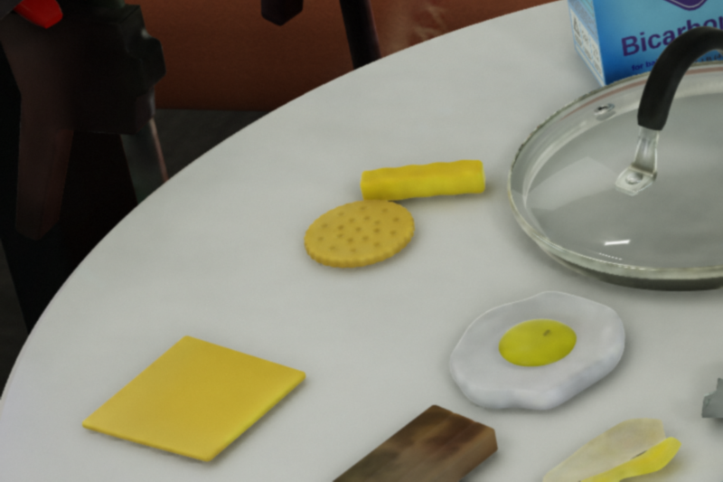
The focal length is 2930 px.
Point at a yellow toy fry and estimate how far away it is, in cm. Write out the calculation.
Pixel: (460, 179)
Endpoints: (360, 185), (485, 175)
Apparent span = sqrt((485 - 360)**2 + (185 - 175)**2) = 125 px
Real span ~ 5.4 cm
Distance = focal length * real span / apparent span = 2930 * 5.4 / 125 = 126.6 cm
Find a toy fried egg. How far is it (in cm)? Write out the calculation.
Pixel: (586, 338)
Endpoints: (454, 379), (622, 326)
Apparent span = sqrt((622 - 454)**2 + (379 - 326)**2) = 176 px
Real span ~ 6.9 cm
Distance = focal length * real span / apparent span = 2930 * 6.9 / 176 = 114.9 cm
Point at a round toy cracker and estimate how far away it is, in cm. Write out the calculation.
Pixel: (353, 238)
Endpoints: (304, 247), (413, 220)
Apparent span = sqrt((413 - 304)**2 + (247 - 220)**2) = 112 px
Real span ~ 4.8 cm
Distance = focal length * real span / apparent span = 2930 * 4.8 / 112 = 125.6 cm
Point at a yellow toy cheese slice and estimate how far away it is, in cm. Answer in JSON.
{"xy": [188, 379], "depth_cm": 116.6}
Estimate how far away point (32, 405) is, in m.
1.17
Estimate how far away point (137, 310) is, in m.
1.22
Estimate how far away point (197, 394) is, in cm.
115.6
